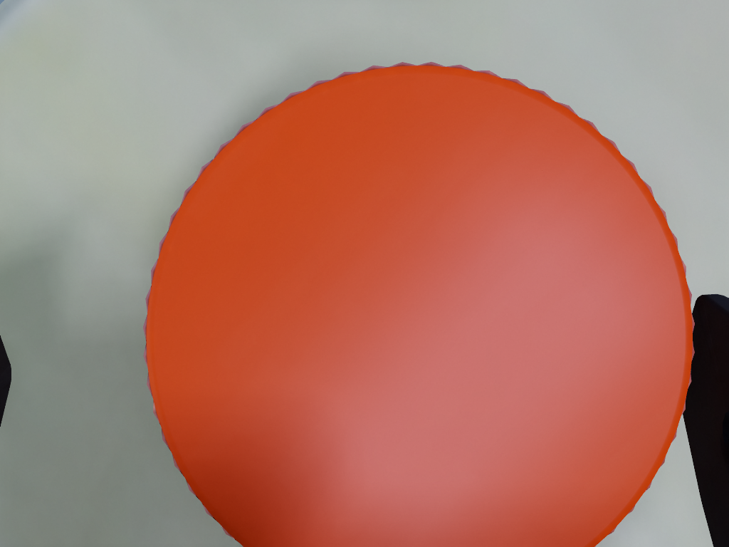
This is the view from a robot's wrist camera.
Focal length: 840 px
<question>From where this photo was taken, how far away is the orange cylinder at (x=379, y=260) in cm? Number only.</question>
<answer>8</answer>
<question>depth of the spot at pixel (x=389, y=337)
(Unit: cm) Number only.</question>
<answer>8</answer>
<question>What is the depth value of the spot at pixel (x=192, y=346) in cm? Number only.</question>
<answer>8</answer>
